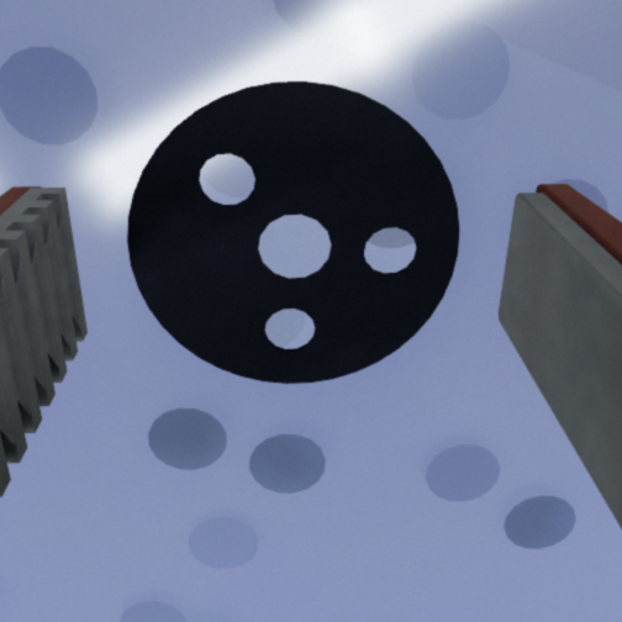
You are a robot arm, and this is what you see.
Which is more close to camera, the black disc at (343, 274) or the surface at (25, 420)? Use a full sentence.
In the comparison between the black disc at (343, 274) and the surface at (25, 420), the closer to the camera is the surface at (25, 420).
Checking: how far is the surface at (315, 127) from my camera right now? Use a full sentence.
The surface at (315, 127) appears at a camera distance of 7.7 cm.
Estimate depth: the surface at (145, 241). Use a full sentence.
The z-distance from the camera to the surface at (145, 241) is 8.4 cm.
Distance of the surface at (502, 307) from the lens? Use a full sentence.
The distance between the camera and the surface at (502, 307) comes out to 8.0 cm.
